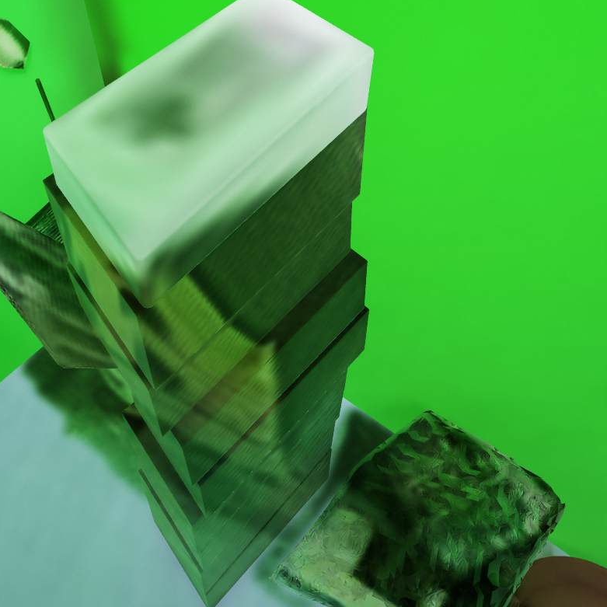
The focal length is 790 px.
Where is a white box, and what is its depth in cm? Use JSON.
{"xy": [155, 211], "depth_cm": 39.4}
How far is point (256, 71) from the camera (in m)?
0.441
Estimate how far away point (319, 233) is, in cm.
52.2
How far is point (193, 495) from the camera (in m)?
0.611
